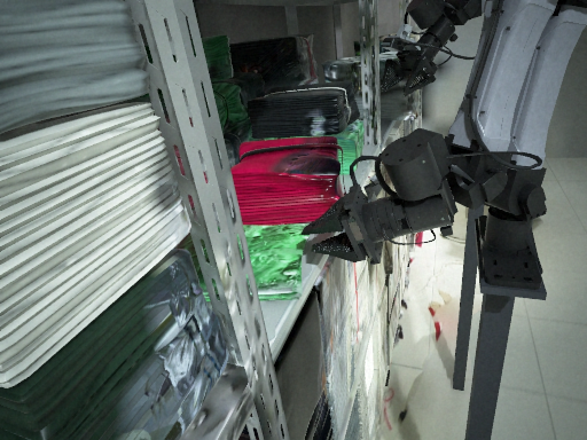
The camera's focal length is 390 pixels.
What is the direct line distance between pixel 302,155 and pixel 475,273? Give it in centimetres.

about 84.1 cm

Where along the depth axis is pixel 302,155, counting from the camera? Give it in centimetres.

about 81.2 cm

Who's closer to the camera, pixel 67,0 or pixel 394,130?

pixel 67,0

